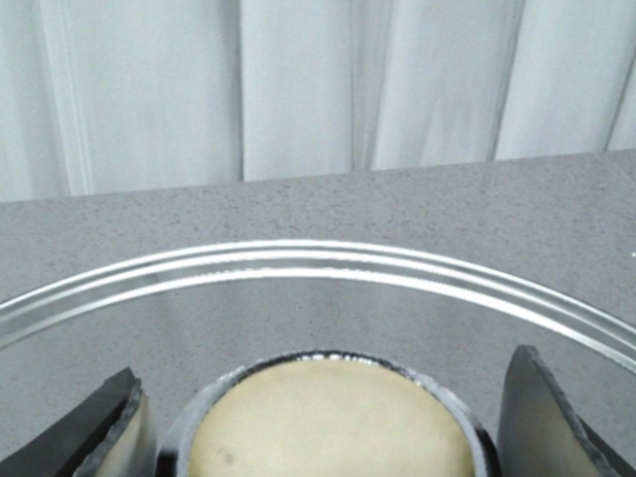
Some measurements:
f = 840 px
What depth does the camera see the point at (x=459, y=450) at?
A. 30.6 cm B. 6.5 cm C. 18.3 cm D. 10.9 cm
D
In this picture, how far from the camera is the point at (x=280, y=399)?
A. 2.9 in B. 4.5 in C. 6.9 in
B
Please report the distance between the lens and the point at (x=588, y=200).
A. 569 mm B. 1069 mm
A
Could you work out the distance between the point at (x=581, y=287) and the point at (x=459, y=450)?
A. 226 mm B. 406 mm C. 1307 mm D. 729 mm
B
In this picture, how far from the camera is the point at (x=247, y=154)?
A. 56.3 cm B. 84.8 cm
A
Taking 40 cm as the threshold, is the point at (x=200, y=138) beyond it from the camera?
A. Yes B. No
A
